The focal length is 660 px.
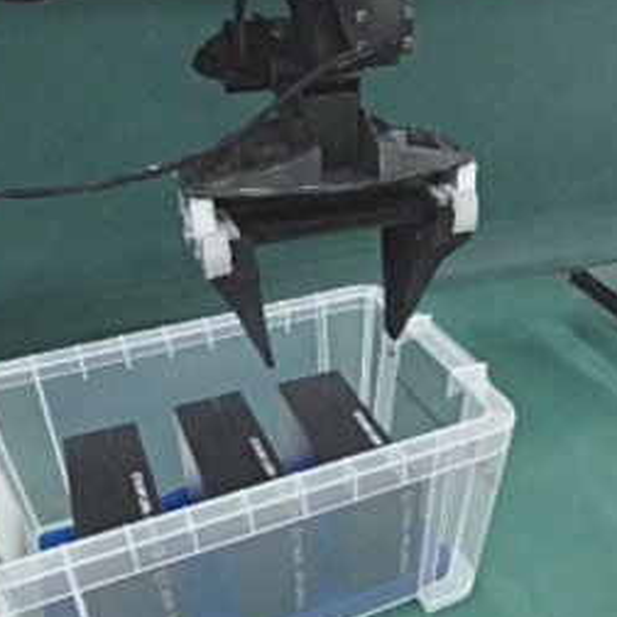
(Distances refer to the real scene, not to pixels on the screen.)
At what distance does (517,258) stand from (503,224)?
1.88 inches

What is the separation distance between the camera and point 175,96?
655mm

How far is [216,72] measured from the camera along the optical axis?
410 mm

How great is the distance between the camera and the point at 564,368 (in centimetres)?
70.6

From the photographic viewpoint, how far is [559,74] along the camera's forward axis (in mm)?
761

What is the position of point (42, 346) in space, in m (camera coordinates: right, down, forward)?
(-0.278, 0.043, 0.700)

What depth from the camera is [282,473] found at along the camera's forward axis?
0.411 meters

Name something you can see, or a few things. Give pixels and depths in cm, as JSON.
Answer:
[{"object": "dark grey box", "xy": [228, 476], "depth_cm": 41.0}]

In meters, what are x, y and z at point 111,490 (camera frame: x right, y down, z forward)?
(-0.123, 0.115, 0.405)

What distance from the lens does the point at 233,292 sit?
13.51 inches

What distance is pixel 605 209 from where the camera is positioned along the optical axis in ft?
2.819

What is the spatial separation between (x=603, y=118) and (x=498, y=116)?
141mm

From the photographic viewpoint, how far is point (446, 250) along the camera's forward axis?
373mm

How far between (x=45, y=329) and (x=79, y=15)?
0.969ft
